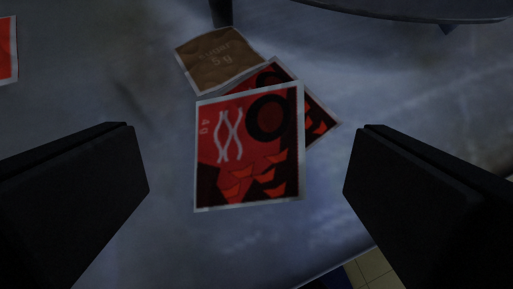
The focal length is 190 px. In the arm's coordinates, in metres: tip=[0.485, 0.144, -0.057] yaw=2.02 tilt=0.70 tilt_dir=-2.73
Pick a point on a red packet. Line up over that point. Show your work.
Red packet: at (258, 156)
Where the gripper would land: (246, 172)
Gap right in the image: about 0.006 m
Gap up in the image: about 0.008 m
Image right, in the arm's axes = (cos(yaw), sin(yaw)) = (cos(2.02), sin(2.02)) = (-0.434, 0.901)
Image up, in the arm's axes = (-sin(yaw), cos(yaw)) = (-0.901, -0.434)
Move = gap right * image right + gap up * image up = 0.006 * (-0.434, 0.901) + 0.008 * (-0.901, -0.434) = (-0.010, 0.002) m
New position = tip + move = (0.485, 0.144) + (-0.010, 0.002) = (0.475, 0.146) m
Length of the move = sqrt((-0.010)^2 + 0.002^2) = 0.010 m
Lined up already (within 0.02 m)? 0.010 < 0.02, so yes
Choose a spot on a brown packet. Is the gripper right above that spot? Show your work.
Brown packet: at (202, 52)
Where the gripper would land: (246, 172)
Gap right in the image: about -0.029 m
Gap up in the image: about 0.074 m
Image right, in the arm's axes = (cos(yaw), sin(yaw)) = (cos(2.02), sin(2.02)) = (-0.434, 0.901)
Image up, in the arm's axes = (-sin(yaw), cos(yaw)) = (-0.901, -0.434)
Move = gap right * image right + gap up * image up = -0.029 * (-0.434, 0.901) + 0.074 * (-0.901, -0.434) = (-0.054, -0.058) m
New position = tip + move = (0.485, 0.144) + (-0.054, -0.058) = (0.431, 0.086) m
Length of the move = sqrt((-0.054)^2 + (-0.058)^2) = 0.079 m
Lined up (within 0.02 m)? 0.079 >= 0.02, so no
